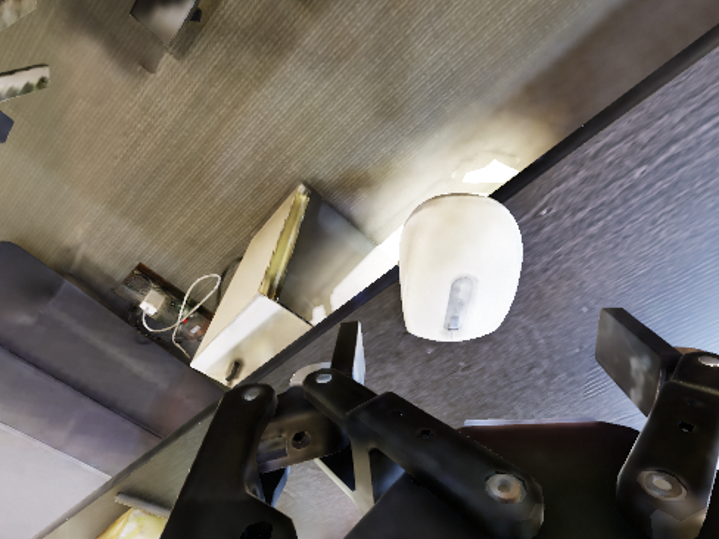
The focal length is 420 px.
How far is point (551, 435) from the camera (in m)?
0.09
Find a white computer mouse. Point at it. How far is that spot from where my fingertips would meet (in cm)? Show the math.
Where the fingertips would meet: at (471, 323), depth ≈ 16.9 cm
White computer mouse: at (456, 239), depth ≈ 19.4 cm
Ahead = object depth − fingertip depth = 19.4 − 16.9 = 2.5 cm
Right of the fingertips ≈ -0.1 cm
Down from the fingertips ≈ -3.7 cm
Total distance = √(ahead² + right² + down²) = √(2.5² + (-0.1)² + (-3.7)²) = 4.5 cm
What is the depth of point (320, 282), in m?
0.73
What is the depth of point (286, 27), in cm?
78.4
